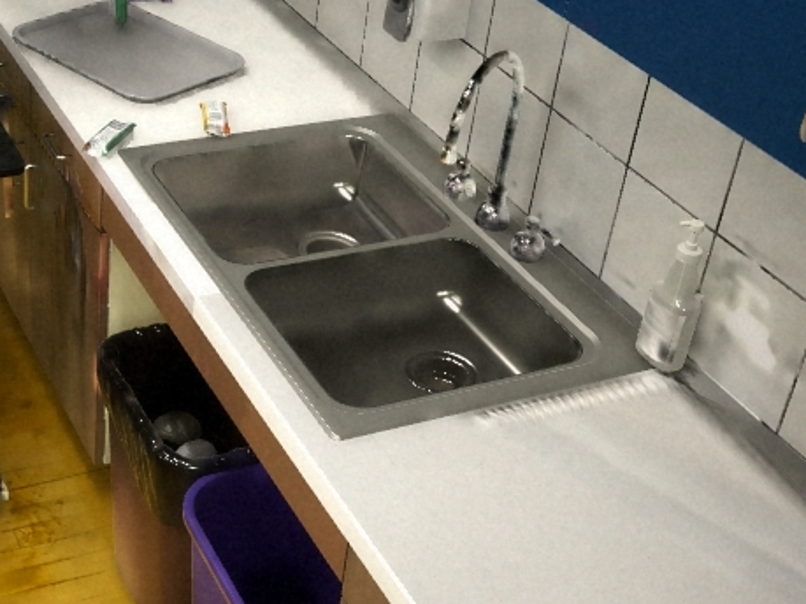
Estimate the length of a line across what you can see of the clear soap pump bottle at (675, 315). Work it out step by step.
Actual size ~ 7.4 cm
Endpoints: (646, 307), (696, 321)
Apparent size = sqrt((696 - 646)**2 + (321 - 307)**2) = 52 px
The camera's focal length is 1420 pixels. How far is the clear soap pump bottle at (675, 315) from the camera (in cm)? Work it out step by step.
Distance from the camera = focal length * actual size / apparent size = 1420 * 7.4 / 52 = 202.1 cm
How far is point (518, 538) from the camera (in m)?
1.70
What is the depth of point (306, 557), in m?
2.42
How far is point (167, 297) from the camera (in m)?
2.31
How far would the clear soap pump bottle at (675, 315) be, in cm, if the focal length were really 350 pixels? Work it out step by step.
Distance from the camera = focal length * actual size / apparent size = 350 * 7.4 / 52 = 49.8 cm
